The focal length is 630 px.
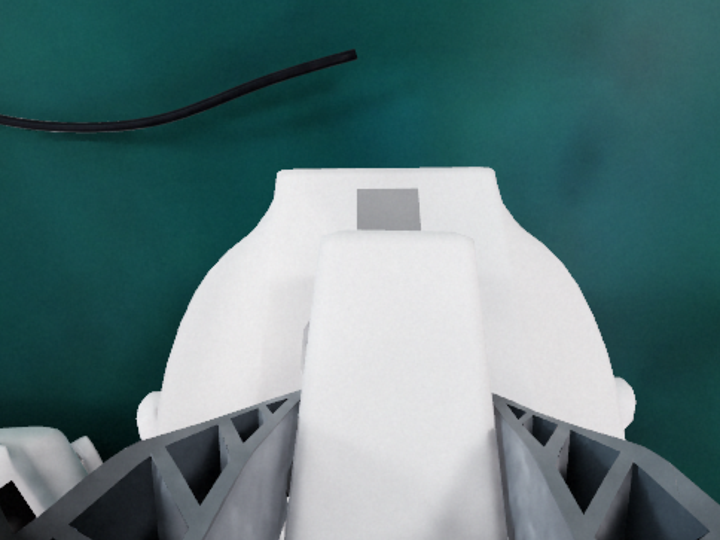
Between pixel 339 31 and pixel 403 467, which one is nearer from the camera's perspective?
pixel 403 467

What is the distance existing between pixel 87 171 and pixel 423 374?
0.245 meters

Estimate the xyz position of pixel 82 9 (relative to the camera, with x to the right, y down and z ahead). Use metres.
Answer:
(-0.123, -0.117, 0.287)

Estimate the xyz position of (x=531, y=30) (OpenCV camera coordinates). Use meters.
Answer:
(0.077, -0.108, 0.272)

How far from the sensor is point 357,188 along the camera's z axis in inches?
6.70

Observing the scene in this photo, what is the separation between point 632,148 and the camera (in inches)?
10.85

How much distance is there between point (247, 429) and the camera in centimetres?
10.2

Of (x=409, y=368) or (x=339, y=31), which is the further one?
(x=339, y=31)

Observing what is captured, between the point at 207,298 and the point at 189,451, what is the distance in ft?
0.260

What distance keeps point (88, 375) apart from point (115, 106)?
0.127 metres

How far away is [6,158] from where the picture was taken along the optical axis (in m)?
0.299

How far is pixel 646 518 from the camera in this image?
76mm

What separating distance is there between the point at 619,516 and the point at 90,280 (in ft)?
0.914

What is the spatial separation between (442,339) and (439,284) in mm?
11

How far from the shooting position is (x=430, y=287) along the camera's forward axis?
0.111m

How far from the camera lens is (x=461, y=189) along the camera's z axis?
0.169 metres

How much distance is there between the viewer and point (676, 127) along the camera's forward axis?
0.273 m

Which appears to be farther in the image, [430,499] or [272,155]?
[272,155]

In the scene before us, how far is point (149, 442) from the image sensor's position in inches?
3.31

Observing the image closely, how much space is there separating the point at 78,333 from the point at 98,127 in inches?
3.85

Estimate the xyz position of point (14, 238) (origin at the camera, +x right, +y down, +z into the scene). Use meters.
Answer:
(-0.159, -0.015, 0.304)
